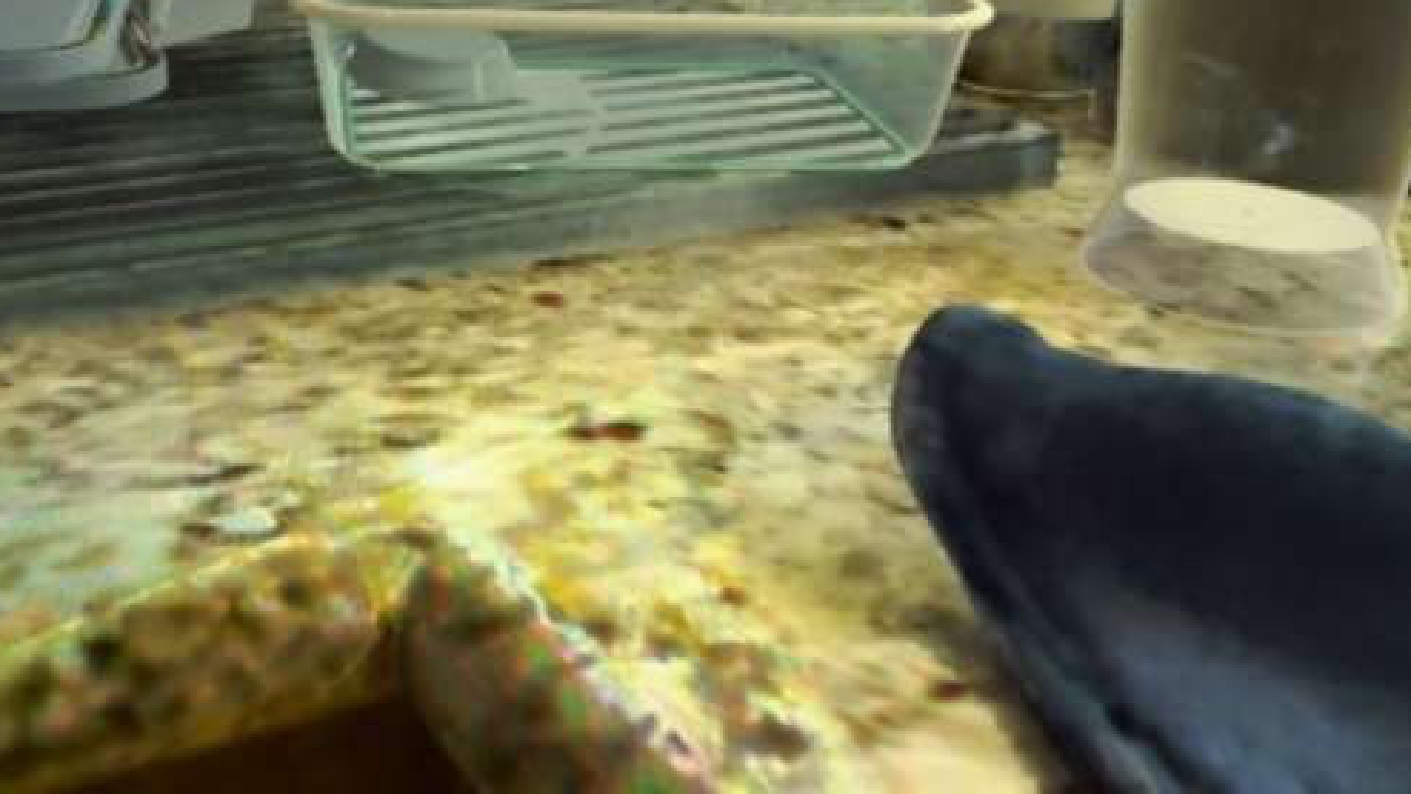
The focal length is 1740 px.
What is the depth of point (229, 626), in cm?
30.0
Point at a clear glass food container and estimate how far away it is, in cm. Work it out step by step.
Pixel: (666, 35)
Edges: (314, 44), (965, 44)
Span in the image = 965 - 314 = 651 px
True span: about 18.4 cm
Distance from the camera = focal length * true span / span in the image = 1740 * 18.4 / 651 = 49.2 cm
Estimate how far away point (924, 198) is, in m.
0.54
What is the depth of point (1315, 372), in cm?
43.1
